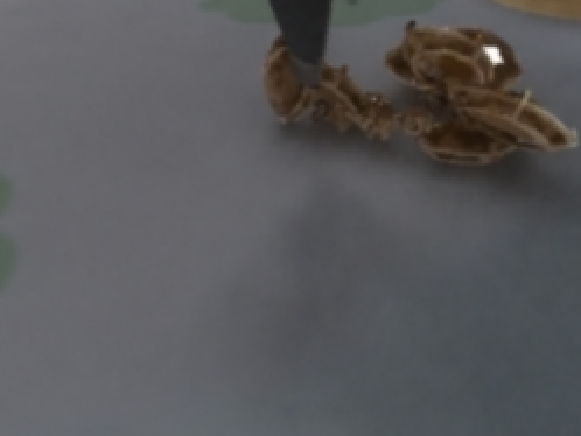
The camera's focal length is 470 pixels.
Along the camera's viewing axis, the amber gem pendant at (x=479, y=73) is 2.8 in out.
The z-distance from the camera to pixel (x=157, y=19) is 6.0 in.
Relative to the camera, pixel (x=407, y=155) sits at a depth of 3.2 in.
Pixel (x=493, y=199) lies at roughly 2.7 in from the camera.
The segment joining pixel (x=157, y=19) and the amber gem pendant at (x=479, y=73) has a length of 4.7 in.
